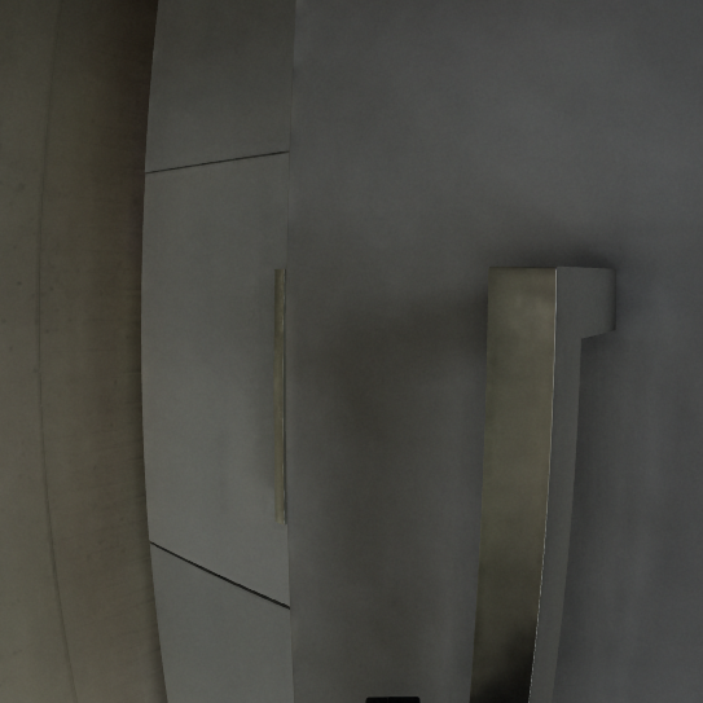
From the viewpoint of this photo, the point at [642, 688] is 12.3 centimeters away.
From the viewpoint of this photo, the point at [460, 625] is 15.1 centimeters away.
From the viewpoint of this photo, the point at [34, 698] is 78.8 centimeters away.
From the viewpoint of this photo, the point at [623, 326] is 12.2 centimeters away.
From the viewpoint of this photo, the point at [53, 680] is 81.3 centimeters away.
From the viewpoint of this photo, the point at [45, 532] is 80.4 centimeters away.
